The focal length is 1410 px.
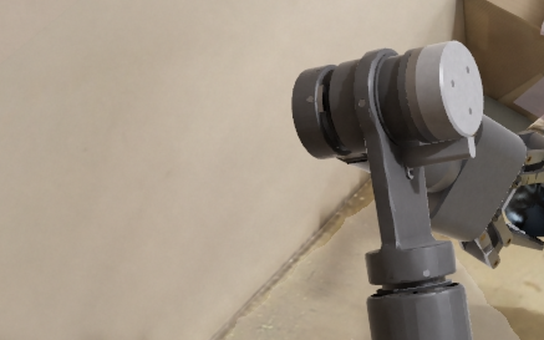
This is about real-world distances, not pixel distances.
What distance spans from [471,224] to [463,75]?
22.0cm

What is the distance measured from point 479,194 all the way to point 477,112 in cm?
18.4

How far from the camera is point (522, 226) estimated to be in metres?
1.111

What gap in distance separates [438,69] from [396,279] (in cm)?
12.3

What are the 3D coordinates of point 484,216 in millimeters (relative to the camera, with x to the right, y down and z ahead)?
(154, 33, 1017)

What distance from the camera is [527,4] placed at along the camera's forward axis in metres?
1.508

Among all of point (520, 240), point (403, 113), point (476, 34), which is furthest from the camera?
point (476, 34)

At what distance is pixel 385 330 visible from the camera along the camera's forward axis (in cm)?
81.4

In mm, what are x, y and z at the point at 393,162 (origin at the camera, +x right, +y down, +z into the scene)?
(71, -4, 819)

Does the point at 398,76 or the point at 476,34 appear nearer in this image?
the point at 398,76

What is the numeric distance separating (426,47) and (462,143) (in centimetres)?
5.9

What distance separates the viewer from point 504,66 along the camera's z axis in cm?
158.0

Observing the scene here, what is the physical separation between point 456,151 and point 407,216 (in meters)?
0.048

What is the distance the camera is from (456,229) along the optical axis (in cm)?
99.9

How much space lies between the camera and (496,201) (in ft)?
3.340

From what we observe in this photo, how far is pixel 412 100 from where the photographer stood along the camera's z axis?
0.796 metres

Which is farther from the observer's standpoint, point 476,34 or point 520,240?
point 476,34

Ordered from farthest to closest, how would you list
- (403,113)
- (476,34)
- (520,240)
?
(476,34) > (520,240) > (403,113)

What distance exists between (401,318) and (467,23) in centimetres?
82.2

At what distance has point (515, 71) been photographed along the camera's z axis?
157.1cm

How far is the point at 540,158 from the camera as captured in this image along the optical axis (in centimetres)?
104.6

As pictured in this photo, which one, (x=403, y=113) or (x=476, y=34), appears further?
(x=476, y=34)

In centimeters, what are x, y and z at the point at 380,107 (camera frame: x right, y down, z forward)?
(6.2, -3.6, 81.0)
